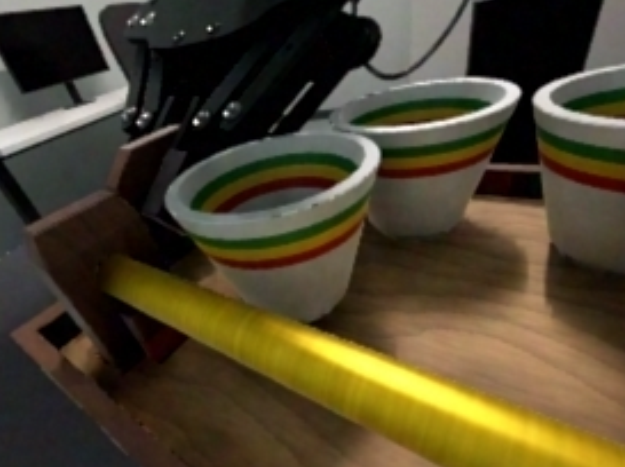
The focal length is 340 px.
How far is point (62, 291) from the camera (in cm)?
6.1
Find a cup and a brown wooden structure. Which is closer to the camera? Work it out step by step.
Cup: pixel (257, 202), depth ≈ 8.1 cm
Brown wooden structure: pixel (72, 248), depth ≈ 6.1 cm
Depths: 6.1 < 8.1
Closer to the camera: brown wooden structure
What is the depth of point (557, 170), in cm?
6.1
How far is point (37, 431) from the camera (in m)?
0.191
